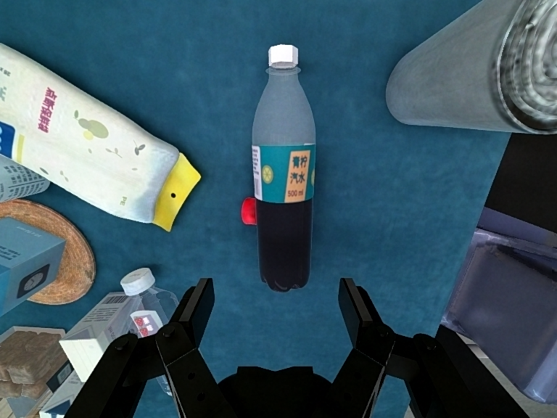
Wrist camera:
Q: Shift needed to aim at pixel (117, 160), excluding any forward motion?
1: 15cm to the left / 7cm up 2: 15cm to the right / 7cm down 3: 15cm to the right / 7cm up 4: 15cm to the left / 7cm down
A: 1
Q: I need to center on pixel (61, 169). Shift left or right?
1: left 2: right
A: 1
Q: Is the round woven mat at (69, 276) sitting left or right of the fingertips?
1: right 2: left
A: 2
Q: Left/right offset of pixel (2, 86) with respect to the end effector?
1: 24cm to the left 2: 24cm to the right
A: 1
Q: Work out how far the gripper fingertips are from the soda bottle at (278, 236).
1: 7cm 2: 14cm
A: 1
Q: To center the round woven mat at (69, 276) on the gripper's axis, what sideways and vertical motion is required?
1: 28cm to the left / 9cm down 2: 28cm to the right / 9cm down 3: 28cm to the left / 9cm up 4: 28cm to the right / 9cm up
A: 1
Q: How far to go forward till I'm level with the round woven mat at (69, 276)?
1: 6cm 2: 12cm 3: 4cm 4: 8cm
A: 2
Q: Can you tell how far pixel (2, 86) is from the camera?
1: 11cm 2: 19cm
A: 2
